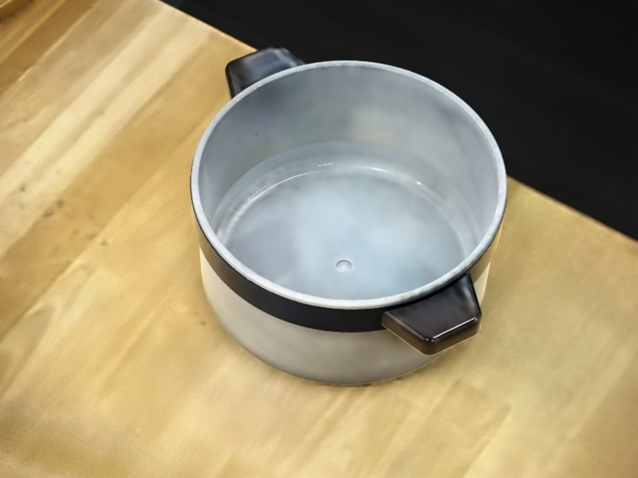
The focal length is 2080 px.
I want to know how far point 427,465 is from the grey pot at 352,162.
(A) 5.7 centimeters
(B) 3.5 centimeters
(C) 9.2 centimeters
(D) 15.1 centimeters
(D) 15.1 centimeters
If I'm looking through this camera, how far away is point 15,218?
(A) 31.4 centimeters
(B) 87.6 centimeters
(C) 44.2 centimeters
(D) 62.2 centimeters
(B) 87.6 centimeters
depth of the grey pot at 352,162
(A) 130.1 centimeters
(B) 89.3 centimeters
(B) 89.3 centimeters
